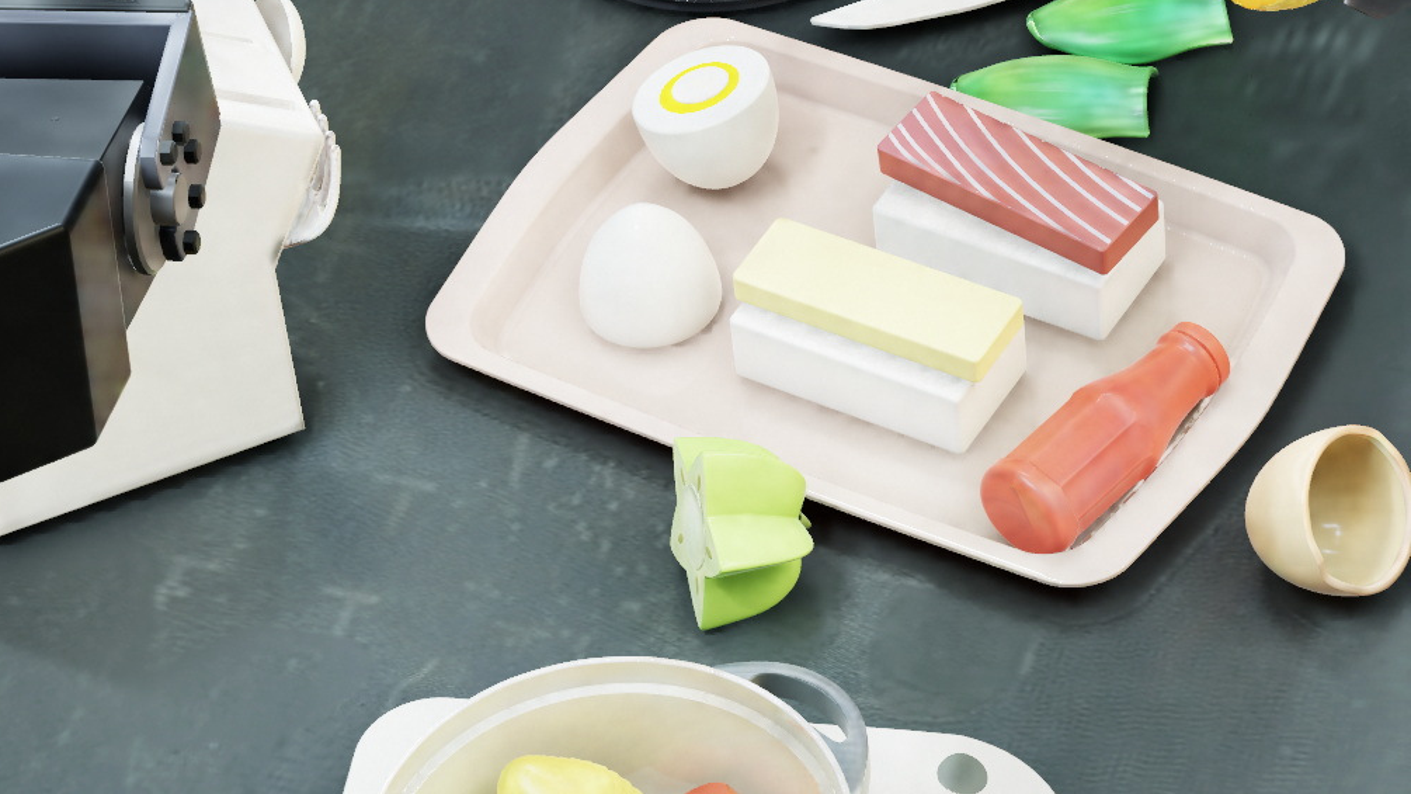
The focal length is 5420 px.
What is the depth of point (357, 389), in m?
1.49
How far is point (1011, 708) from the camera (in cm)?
138.5
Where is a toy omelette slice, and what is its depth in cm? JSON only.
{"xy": [838, 300], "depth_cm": 143.6}
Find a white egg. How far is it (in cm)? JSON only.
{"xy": [653, 297], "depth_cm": 146.7}
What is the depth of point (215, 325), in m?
1.43
